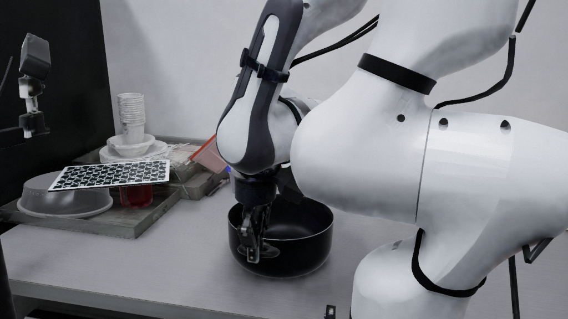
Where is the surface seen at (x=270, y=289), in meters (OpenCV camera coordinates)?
(-0.028, 0.270, 0.919)

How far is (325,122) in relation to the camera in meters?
0.40

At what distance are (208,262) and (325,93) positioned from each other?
722 mm

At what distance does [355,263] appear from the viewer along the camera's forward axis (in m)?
1.02

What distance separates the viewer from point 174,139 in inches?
64.26

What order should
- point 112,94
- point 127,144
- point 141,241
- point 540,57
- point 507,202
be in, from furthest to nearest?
1. point 112,94
2. point 127,144
3. point 540,57
4. point 141,241
5. point 507,202

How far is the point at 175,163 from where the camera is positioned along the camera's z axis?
1368 mm

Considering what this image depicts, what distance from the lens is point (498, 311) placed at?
863mm

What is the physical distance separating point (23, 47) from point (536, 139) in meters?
0.71

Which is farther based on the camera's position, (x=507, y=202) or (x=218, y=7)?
(x=218, y=7)

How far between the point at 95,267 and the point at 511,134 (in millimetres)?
913

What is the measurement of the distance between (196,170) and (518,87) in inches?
40.67

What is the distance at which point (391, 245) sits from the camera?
1.507 ft

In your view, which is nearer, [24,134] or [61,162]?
[24,134]

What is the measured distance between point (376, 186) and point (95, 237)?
93.7 cm

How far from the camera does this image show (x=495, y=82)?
1.35m

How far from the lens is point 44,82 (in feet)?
4.30

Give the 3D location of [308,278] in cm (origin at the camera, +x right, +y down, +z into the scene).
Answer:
(5.3, 25.9, 95.8)

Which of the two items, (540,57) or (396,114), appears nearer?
(396,114)

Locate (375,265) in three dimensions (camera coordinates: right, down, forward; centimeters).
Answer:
(9.0, 10.5, 43.6)

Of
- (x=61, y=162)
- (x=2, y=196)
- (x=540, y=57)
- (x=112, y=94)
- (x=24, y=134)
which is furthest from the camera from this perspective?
(x=112, y=94)

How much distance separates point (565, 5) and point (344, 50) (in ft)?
2.07

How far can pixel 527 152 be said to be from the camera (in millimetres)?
341
